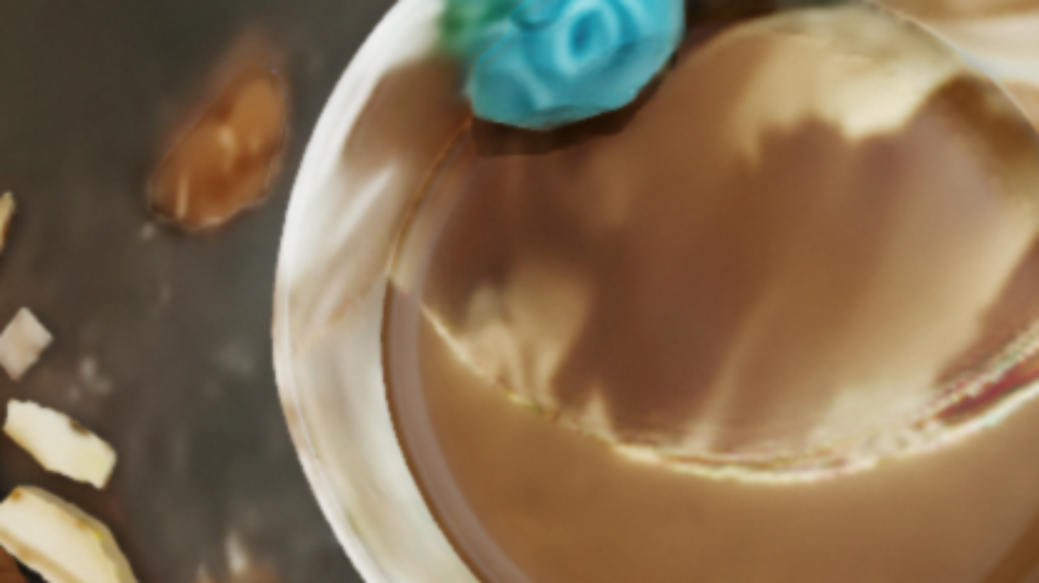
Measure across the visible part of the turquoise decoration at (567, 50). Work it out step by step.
Real size ≈ 4.5 cm
Opposite edges: (478, 58), (680, 41)
Size in pixels = √((680 − 478)² + (58 − 41)²) = 203 px
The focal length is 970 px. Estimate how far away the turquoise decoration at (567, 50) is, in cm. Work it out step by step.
Distance from the camera = focal length × real size / size in pixels = 970 × 4.5 / 203 = 21.5 cm
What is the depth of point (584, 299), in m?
0.220
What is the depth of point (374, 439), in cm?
20.9
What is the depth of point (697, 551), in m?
0.201
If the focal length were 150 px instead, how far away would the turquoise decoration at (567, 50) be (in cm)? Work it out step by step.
Distance from the camera = focal length × real size / size in pixels = 150 × 4.5 / 203 = 3.3 cm
